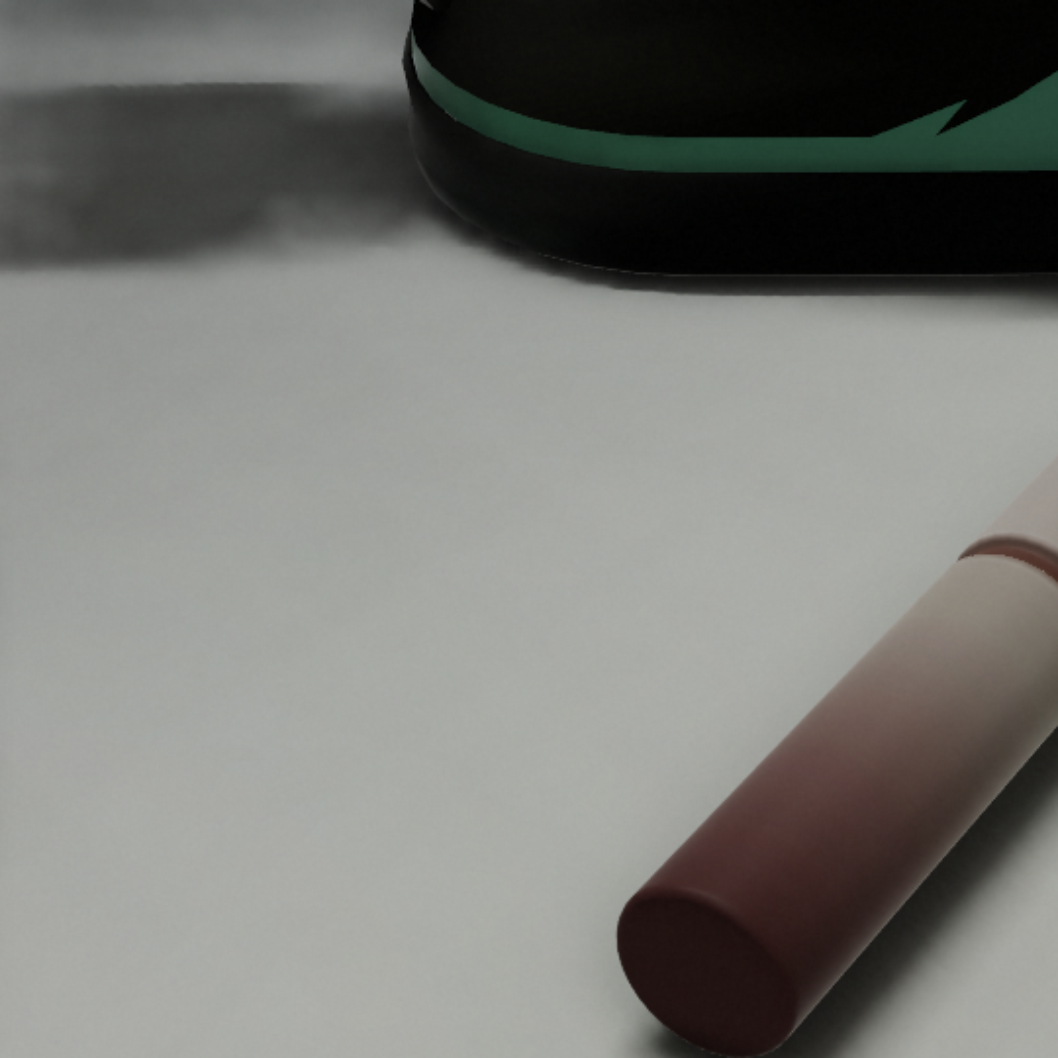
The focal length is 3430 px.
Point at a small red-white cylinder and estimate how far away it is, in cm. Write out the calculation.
Pixel: (718, 972)
Endpoints: (838, 680), (985, 808)
Size in pixels = √((985 - 838)² + (808 - 680)²) = 195 px
Physical size ≈ 1.9 cm
Depth = focal length · physical size / size in pixels = 3430 · 1.9 / 195 = 33.4 cm
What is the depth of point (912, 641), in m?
0.34
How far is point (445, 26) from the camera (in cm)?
46.7
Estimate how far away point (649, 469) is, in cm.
41.1
